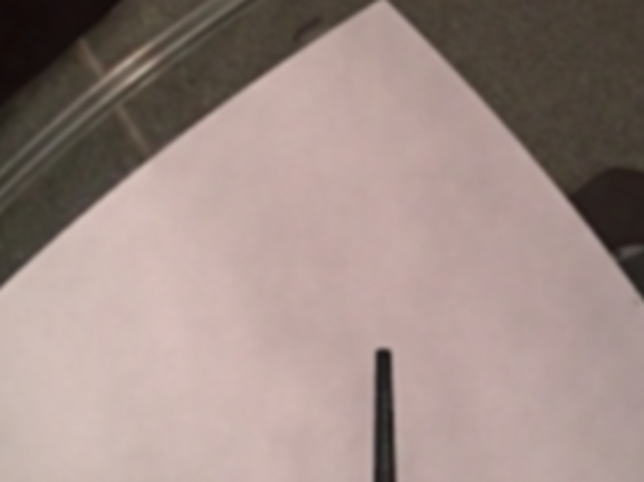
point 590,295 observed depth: 0.232 m
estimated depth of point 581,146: 0.891 m
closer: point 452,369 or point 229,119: Point 452,369
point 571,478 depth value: 0.216 m
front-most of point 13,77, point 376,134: Point 376,134
